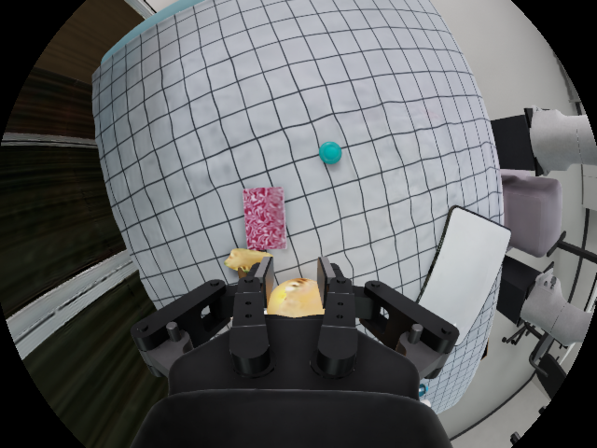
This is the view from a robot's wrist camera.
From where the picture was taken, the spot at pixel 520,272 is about 43 cm away.
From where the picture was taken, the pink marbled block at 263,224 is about 29 cm away.
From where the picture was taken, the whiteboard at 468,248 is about 30 cm away.
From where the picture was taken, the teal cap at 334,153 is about 26 cm away.
